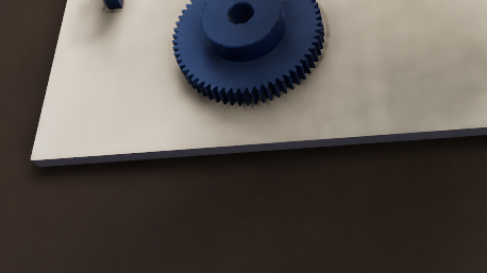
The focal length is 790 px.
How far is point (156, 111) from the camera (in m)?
0.32
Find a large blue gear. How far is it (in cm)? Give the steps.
Location: (216, 33)
Edge pixels: (176, 58), (321, 17)
Size in pixels = √((321 − 176)² + (58 − 17)²) = 151 px
True size ≈ 6.1 cm
Depth = focal length × true size / size in pixels = 790 × 6.1 / 151 = 31.9 cm
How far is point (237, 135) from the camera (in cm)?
30.9
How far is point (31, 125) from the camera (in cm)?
33.4
